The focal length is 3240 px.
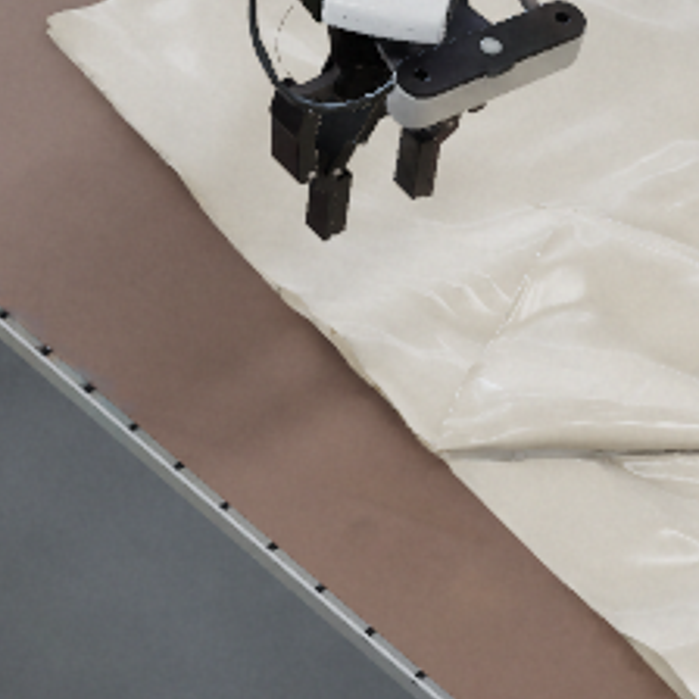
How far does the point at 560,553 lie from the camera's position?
1.796 meters

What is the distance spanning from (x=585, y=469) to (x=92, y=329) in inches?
11.90

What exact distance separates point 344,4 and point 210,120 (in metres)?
0.380

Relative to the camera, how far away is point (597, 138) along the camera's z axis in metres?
2.051

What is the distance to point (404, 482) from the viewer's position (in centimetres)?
182.9

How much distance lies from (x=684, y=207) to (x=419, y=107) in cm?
36.5

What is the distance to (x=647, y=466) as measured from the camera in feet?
6.058

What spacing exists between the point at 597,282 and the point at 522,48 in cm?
27.0

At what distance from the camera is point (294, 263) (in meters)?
1.948

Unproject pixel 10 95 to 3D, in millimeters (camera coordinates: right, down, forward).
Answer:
(-215, -161, 2048)

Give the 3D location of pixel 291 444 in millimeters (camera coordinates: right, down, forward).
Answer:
(-33, 54, 1843)

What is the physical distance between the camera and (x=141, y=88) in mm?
2054

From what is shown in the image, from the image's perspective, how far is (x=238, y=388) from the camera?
1873mm

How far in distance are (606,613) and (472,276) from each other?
0.848ft

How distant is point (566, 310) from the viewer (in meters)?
1.931

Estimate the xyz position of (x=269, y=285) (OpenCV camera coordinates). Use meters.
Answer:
(-0.048, -0.038, 1.938)

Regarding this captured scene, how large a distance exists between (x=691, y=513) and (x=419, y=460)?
15.5 cm

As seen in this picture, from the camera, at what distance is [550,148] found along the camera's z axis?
2043mm
